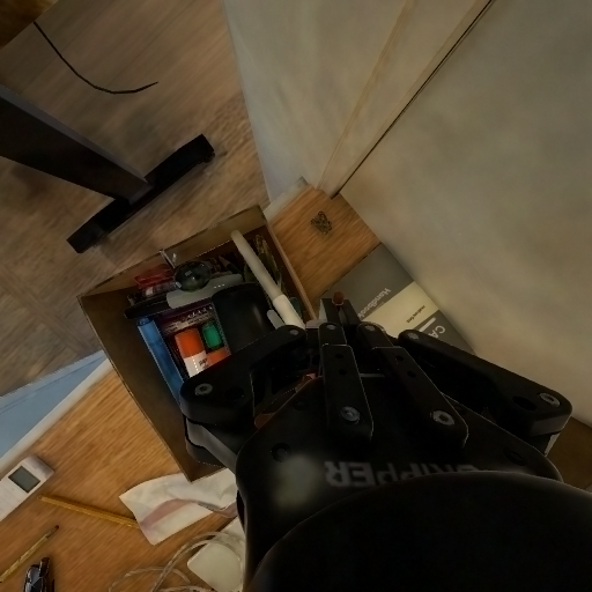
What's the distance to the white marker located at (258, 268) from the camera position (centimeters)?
27.7 cm.

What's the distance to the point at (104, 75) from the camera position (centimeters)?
96.2 cm.

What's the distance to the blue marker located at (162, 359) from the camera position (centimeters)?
28.7 cm.

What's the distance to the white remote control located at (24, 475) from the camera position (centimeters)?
36.1 cm.

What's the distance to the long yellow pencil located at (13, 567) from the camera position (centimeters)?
38.7 cm.

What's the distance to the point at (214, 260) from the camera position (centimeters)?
33.0 cm.

